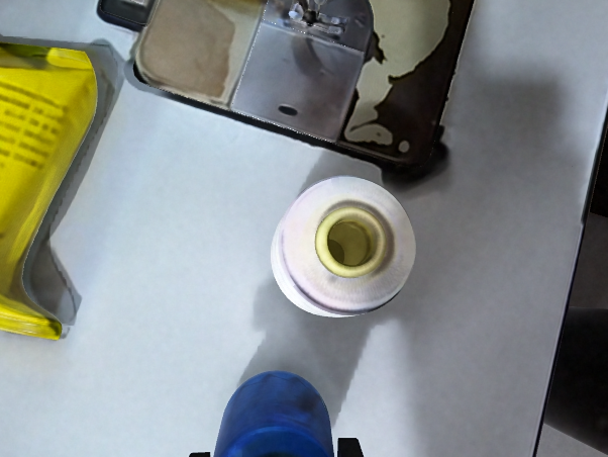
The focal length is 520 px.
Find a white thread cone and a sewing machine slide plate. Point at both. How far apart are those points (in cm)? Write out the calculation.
White thread cone: at (304, 259), depth ≈ 17.8 cm
Sewing machine slide plate: at (271, 90), depth ≈ 29.7 cm
Difference across the image ≈ 8.6 cm
Depth difference = 29.7 - 17.8 = 11.9 cm
Distance = √(difference across the image² + depth difference²) = √(8.6² + 11.9²) = 14.7 cm
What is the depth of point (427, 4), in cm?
31.1
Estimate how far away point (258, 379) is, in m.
0.245
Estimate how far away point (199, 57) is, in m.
0.298
